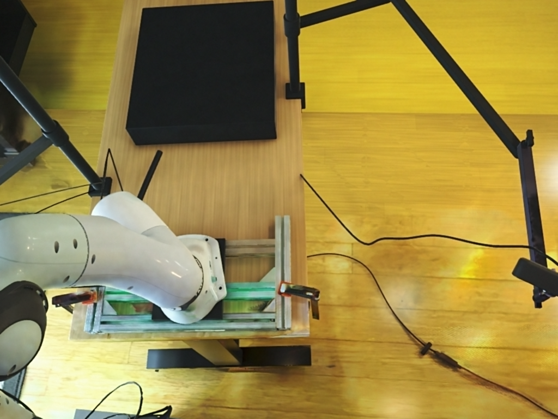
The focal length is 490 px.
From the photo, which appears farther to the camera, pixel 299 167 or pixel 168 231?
pixel 299 167

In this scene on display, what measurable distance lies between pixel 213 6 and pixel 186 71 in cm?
26.1

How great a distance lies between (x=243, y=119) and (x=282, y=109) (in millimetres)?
168

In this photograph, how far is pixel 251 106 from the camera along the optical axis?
54.31 inches

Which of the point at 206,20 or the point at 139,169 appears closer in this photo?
the point at 139,169

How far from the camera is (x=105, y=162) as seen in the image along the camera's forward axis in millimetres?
1287

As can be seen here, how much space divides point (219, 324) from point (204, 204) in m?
0.345

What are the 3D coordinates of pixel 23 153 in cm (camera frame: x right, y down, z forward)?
(-58.5, -12.9, 112.8)

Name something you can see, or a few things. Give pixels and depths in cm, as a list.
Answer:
- black flat box [180,90]: 141.9 cm

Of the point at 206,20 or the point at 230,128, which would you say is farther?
the point at 206,20

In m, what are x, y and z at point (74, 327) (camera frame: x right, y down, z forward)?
(-0.516, 0.298, 1.241)

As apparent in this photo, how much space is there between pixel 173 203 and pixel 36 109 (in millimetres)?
434

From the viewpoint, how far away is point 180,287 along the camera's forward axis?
0.830 m

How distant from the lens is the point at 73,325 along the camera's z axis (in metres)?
1.243

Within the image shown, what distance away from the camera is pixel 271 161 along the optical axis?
1406 millimetres

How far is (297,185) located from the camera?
4.490 ft

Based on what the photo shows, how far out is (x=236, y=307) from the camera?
1.236 m

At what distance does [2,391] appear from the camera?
0.730m
